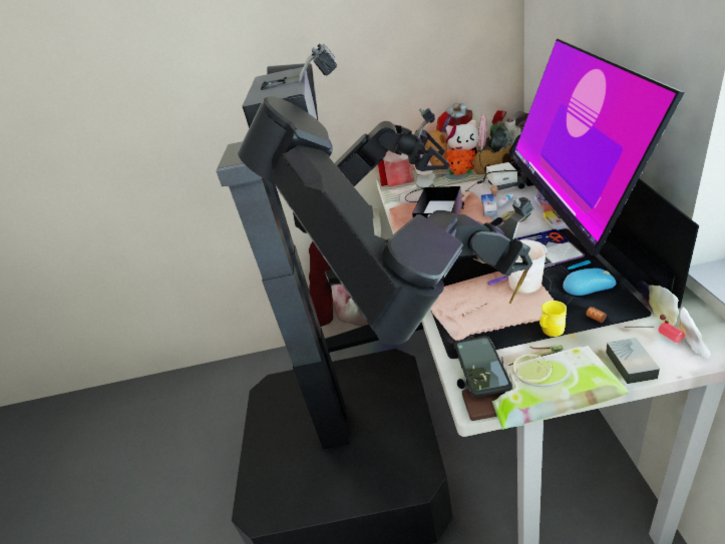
far object the white plush toy seen at [463, 135] vs the green white packet seen at [575, 377]: the white plush toy
the light blue mouse seen at [593, 277] camera range: 108.9 centimetres
depth of the white irregular lobe seen at [691, 338]: 90.8 centimetres
estimated 3D distance, the green white packet seen at [575, 377] to the brown wallet seen at [478, 410]: 18.6 centimetres
the brown wallet seen at [478, 410] distance to camera: 88.0 centimetres
est. distance the white plush toy seen at [463, 135] to the white irregular lobe seen at [691, 338]: 102.8 centimetres
